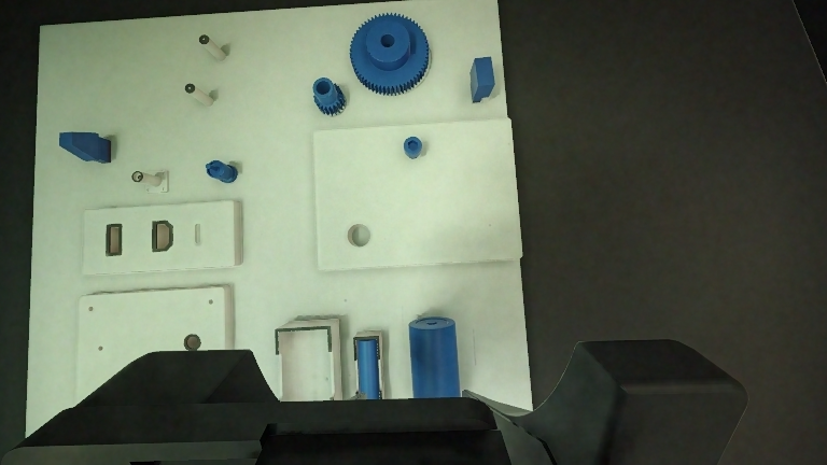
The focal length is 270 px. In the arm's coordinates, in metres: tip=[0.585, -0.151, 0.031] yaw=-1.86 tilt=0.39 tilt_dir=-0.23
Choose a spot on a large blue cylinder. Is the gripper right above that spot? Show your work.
Large blue cylinder: pixel (431, 349)
Spot straight below the gripper: (414, 367)
Error right in the picture ≈ 0.012 m
Error up in the picture ≈ 0.014 m
Picture right, in the arm's axes = (cos(yaw), sin(yaw)) = (cos(-1.86), sin(-1.86)) = (-0.285, -0.958)
Picture up, in the arm's axes = (-sin(yaw), cos(yaw)) = (0.958, -0.285)
Move = error right * picture right + error up * picture up = 0.012 * (-0.285, -0.958) + 0.014 * (0.958, -0.285) = (0.010, -0.015) m
Goal = tip + move = (0.585, -0.151) + (0.010, -0.015) = (0.595, -0.166) m
Length of the move = sqrt(0.010^2 + (-0.015)^2) = 0.018 m
Lined up (within 0.02 m)? 0.018 < 0.02, so yes
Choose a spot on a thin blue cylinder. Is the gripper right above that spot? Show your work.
Thin blue cylinder: pixel (368, 377)
Spot straight below the gripper: (414, 367)
Error right in the picture ≈ -0.032 m
Error up in the picture ≈ -0.012 m
Picture right, in the arm's axes = (cos(yaw), sin(yaw)) = (cos(-1.86), sin(-1.86)) = (-0.285, -0.958)
Picture up, in the arm's axes = (-sin(yaw), cos(yaw)) = (0.958, -0.285)
Move = error right * picture right + error up * picture up = -0.032 * (-0.285, -0.958) + (-0.012) * (0.958, -0.285) = (-0.002, 0.034) m
Goal = tip + move = (0.585, -0.151) + (-0.002, 0.034) = (0.583, -0.117) m
Length of the move = sqrt((-0.002)^2 + 0.034^2) = 0.034 m
Lined up (within 0.02 m)? 0.034 >= 0.02, so no
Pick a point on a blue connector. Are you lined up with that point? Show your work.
Blue connector: pixel (487, 83)
Spot straight below the gripper: (414, 367)
Error right in the picture ≈ 0.055 m
Error up in the picture ≈ 0.194 m
Picture right, in the arm's axes = (cos(yaw), sin(yaw)) = (cos(-1.86), sin(-1.86)) = (-0.285, -0.958)
Picture up, in the arm's axes = (-sin(yaw), cos(yaw)) = (0.958, -0.285)
Move = error right * picture right + error up * picture up = 0.055 * (-0.285, -0.958) + 0.194 * (0.958, -0.285) = (0.170, -0.108) m
Goal = tip + move = (0.585, -0.151) + (0.170, -0.108) = (0.755, -0.259) m
Length of the move = sqrt(0.170^2 + (-0.108)^2) = 0.201 m
Lined up (within 0.02 m)? 0.201 >= 0.02, so no
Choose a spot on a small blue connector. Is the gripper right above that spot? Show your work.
Small blue connector: pixel (71, 142)
Spot straight below the gripper: (414, 367)
Error right in the picture ≈ -0.242 m
Error up in the picture ≈ 0.158 m
Picture right, in the arm's axes = (cos(yaw), sin(yaw)) = (cos(-1.86), sin(-1.86)) = (-0.285, -0.958)
Picture up, in the arm's axes = (-sin(yaw), cos(yaw)) = (0.958, -0.285)
Move = error right * picture right + error up * picture up = -0.242 * (-0.285, -0.958) + 0.158 * (0.958, -0.285) = (0.220, 0.187) m
Goal = tip + move = (0.585, -0.151) + (0.220, 0.187) = (0.805, 0.036) m
Length of the move = sqrt(0.220^2 + 0.187^2) = 0.289 m
Lined up (within 0.02 m)? 0.289 >= 0.02, so no
